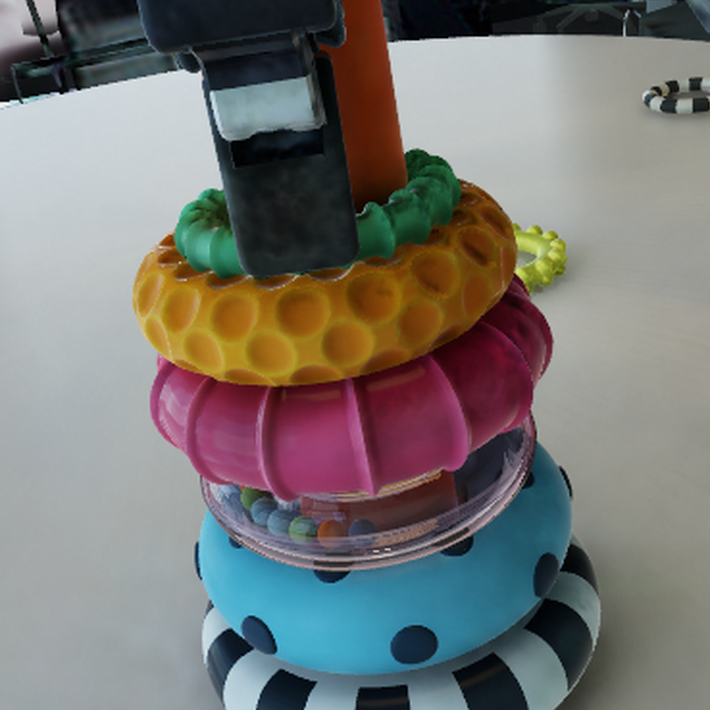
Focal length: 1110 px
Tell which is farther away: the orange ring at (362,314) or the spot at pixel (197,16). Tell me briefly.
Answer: I'd go with the orange ring at (362,314).
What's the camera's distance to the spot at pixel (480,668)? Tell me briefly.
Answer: The camera is 25.9 cm from the spot at pixel (480,668).
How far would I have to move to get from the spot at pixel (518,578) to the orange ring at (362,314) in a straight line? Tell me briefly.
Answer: approx 7.9 cm
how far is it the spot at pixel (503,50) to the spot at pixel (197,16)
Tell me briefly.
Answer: 82.0 cm
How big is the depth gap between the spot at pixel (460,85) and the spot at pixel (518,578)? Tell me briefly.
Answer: Estimated 59.3 cm.
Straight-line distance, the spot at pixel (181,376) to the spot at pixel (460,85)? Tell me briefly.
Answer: That's roughly 64.7 cm.
